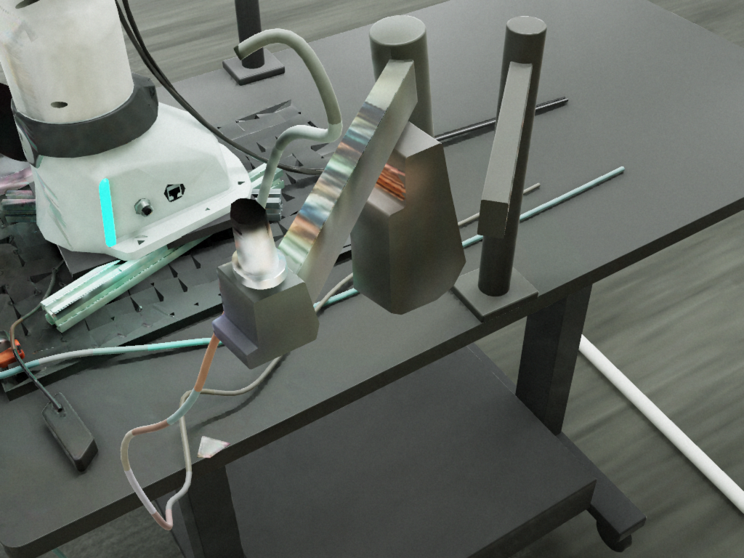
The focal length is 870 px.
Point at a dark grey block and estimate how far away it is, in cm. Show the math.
Location: (83, 452)
Edge pixels: (57, 441), (83, 423)
Size in the image = sqrt((83 - 57)**2 + (441 - 423)**2) = 32 px
True size ~ 2.5 cm
Distance = focal length * true size / size in the image = 870 * 2.5 / 32 = 68.0 cm
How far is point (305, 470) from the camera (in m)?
1.546
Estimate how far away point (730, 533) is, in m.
1.777
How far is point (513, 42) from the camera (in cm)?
67.6
